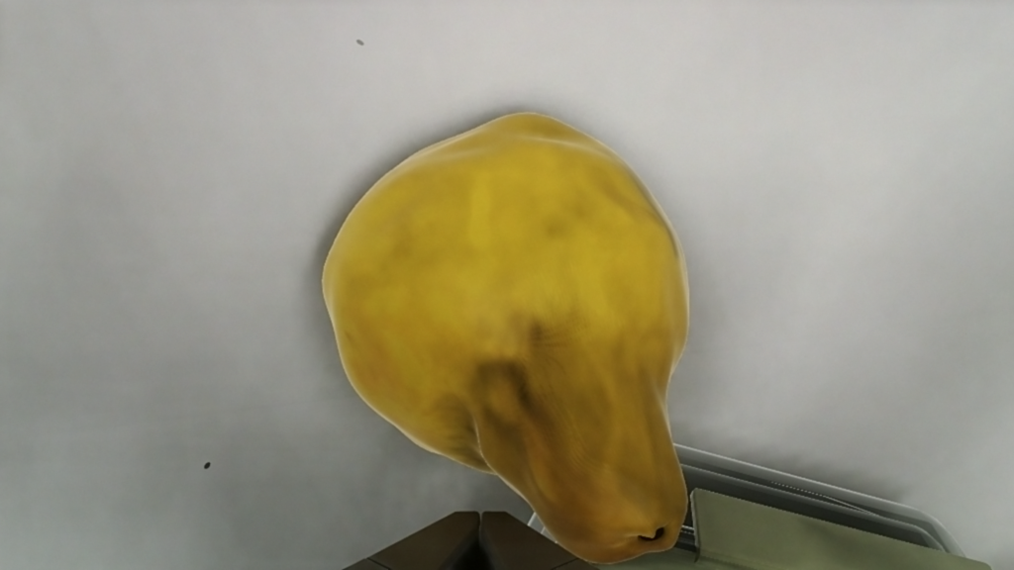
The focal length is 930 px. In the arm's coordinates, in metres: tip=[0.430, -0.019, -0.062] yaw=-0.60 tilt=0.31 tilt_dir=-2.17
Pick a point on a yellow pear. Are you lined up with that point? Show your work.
Yellow pear: pixel (482, 310)
Where the gripper would land: (485, 454)
Offset right in the image ≈ 0.000 m
Offset up in the image ≈ 0.024 m
Image right, in the arm's axes = (cos(yaw), sin(yaw)) = (cos(-0.60), sin(-0.60)) = (0.825, -0.565)
Image up, in the arm's axes = (-sin(yaw), cos(yaw)) = (0.565, 0.825)
Move = offset right × image right + offset up × image up = 0.000 × (0.825, -0.565) + 0.024 × (0.565, 0.825) = (0.014, 0.020) m
New position = tip + move = (0.430, -0.019) + (0.014, 0.020) = (0.444, 0.001) m
Distance to move = √(0.014² + 0.020²) = 0.024 m
Lined up (within 0.02 m)? 0.024 ≥ 0.02, so no
